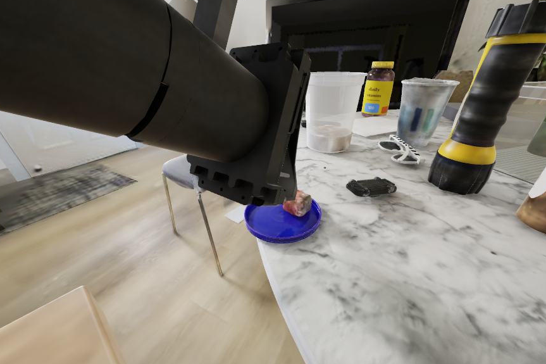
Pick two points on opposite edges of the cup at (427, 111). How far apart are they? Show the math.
Actual size ~ 12.7 cm
Edge pixels: (424, 146), (430, 79)
Size in pixels = sqrt((430 - 424)**2 + (146 - 79)**2) = 67 px
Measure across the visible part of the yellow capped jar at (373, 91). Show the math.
Actual size ~ 8.1 cm
Edge pixels: (364, 90), (390, 95)
Size in pixels = sqrt((390 - 364)**2 + (95 - 90)**2) = 26 px
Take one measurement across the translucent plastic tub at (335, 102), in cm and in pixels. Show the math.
Actual size ~ 17.1 cm
Edge pixels: (322, 152), (339, 72)
Size in pixels = sqrt((339 - 322)**2 + (152 - 72)**2) = 82 px
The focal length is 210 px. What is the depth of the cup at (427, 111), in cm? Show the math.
Depth = focal length * actual size / size in pixels = 210 * 12.7 / 67 = 39.8 cm
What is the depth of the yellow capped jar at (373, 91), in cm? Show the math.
Depth = focal length * actual size / size in pixels = 210 * 8.1 / 26 = 65.4 cm
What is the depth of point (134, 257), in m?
1.093
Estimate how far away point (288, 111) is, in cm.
11.7
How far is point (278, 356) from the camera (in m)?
0.717
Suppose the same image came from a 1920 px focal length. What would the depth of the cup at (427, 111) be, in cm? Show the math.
Depth = focal length * actual size / size in pixels = 1920 * 12.7 / 67 = 363.9 cm
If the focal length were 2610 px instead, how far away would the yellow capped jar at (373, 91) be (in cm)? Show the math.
Depth = focal length * actual size / size in pixels = 2610 * 8.1 / 26 = 813.1 cm
